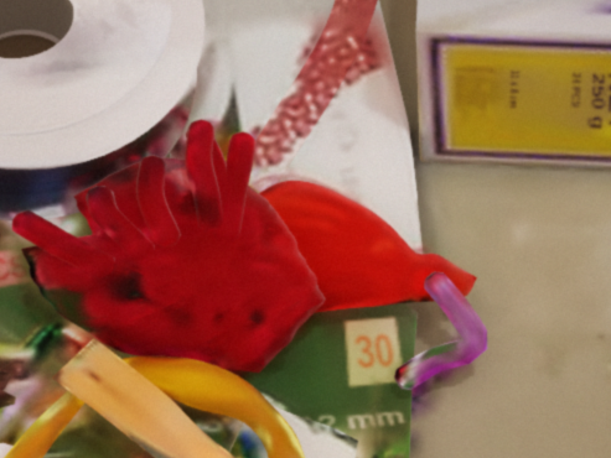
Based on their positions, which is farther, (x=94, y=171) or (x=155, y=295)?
(x=94, y=171)

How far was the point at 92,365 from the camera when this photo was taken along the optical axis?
806 mm

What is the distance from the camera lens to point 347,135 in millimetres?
891

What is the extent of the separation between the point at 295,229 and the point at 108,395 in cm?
8.5

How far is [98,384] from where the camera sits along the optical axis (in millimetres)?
803

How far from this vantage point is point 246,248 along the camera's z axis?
0.82 meters

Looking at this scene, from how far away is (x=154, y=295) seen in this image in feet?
2.68

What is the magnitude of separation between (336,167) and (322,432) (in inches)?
3.92

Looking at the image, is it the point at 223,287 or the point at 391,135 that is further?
the point at 391,135

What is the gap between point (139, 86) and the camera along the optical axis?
2.827ft

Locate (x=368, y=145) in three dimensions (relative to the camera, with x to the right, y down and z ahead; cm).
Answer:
(2.0, -2.7, 88.9)

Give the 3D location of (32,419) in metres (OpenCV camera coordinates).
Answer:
(-0.082, 0.057, 0.839)

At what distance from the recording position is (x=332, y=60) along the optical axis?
2.970 ft

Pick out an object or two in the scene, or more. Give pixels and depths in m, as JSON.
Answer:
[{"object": "red artificial flower", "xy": [205, 270], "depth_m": 0.819}, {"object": "purple bent strip", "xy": [476, 328], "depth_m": 0.822}]

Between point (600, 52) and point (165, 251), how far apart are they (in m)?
0.14

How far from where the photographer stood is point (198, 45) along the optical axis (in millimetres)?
871
